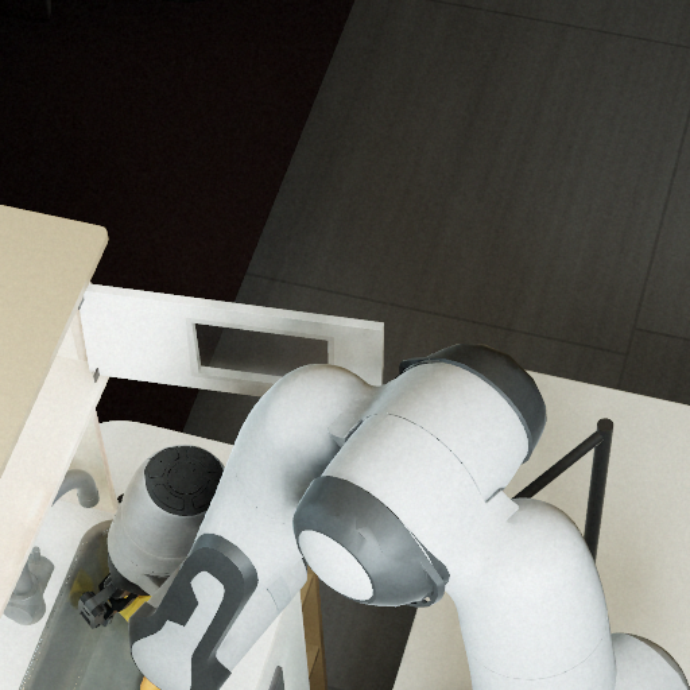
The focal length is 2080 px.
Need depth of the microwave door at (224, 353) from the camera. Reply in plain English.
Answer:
About 6.0 feet from the camera.
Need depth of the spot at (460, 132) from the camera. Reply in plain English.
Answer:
About 10.3 feet from the camera.
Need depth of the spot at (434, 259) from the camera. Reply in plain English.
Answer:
About 9.9 feet from the camera.
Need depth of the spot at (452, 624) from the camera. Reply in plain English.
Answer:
About 7.1 feet from the camera.
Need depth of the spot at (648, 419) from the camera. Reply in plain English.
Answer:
About 7.6 feet from the camera.
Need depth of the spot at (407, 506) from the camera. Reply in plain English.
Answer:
About 4.7 feet from the camera.
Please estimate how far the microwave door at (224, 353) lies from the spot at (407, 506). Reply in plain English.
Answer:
Around 1.4 feet.
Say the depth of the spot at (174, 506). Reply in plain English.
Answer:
It's roughly 5.9 feet from the lens.
